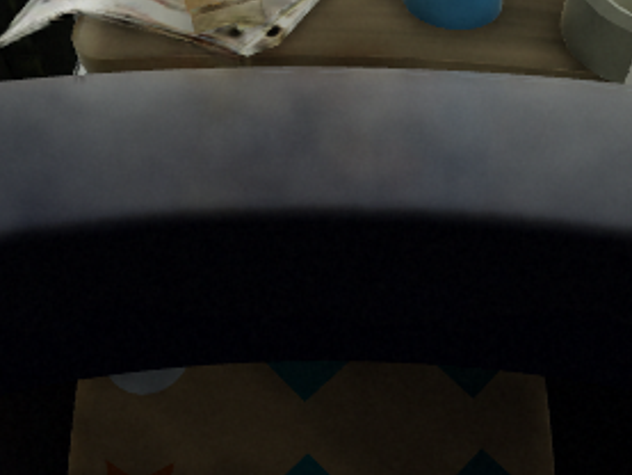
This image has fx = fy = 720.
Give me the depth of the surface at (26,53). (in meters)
Roughly 1.058 meters.
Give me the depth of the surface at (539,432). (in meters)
Roughly 0.077 meters.
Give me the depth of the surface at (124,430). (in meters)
Roughly 0.079 meters.
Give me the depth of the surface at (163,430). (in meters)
Roughly 0.079 meters.
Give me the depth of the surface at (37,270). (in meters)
Roughly 0.025 meters.
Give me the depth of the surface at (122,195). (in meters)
Roughly 0.020 meters.
